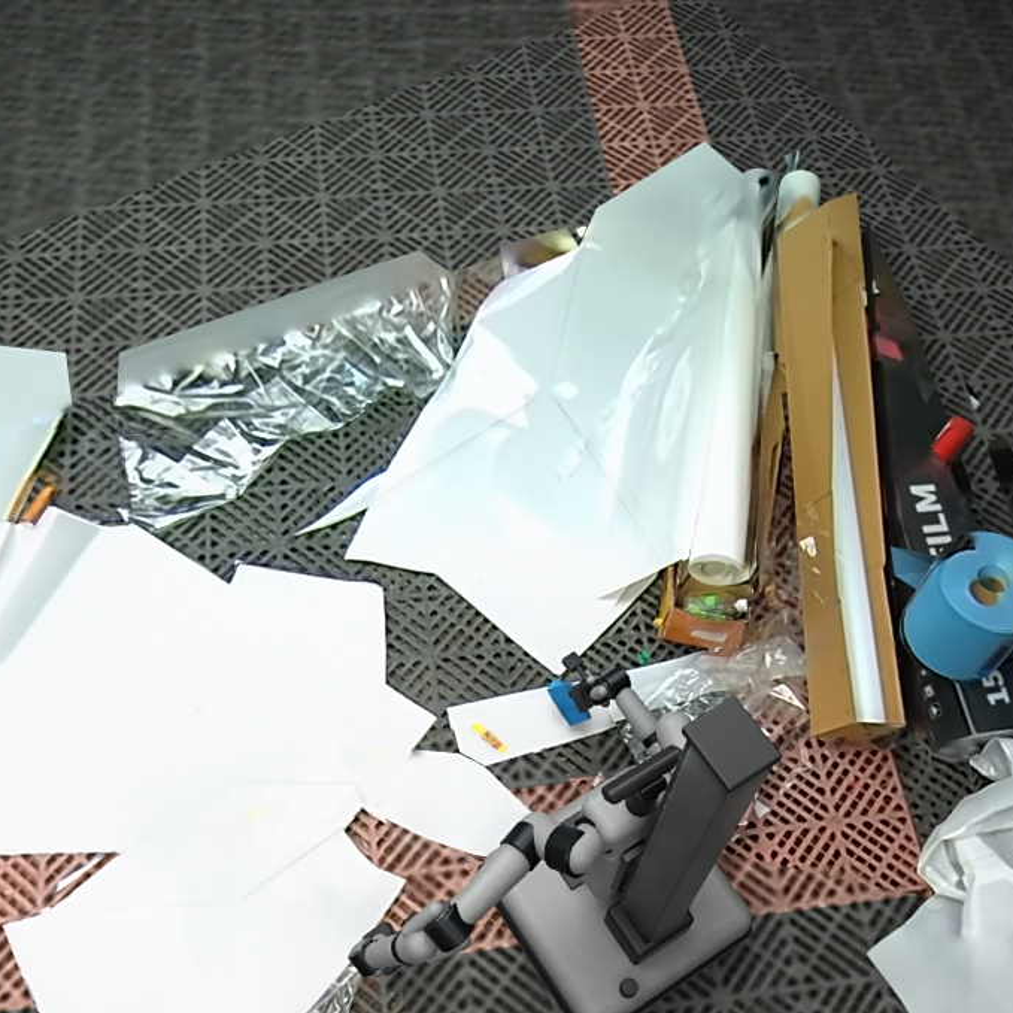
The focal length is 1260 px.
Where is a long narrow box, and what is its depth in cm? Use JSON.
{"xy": [857, 558], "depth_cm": 341.5}
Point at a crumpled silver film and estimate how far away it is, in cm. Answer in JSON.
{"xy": [181, 469], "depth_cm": 362.8}
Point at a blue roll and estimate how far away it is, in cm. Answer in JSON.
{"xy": [967, 624], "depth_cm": 305.0}
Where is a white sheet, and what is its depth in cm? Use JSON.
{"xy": [123, 951], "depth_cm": 285.5}
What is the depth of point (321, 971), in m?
2.94
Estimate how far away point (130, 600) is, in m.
3.42
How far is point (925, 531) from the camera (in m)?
3.52
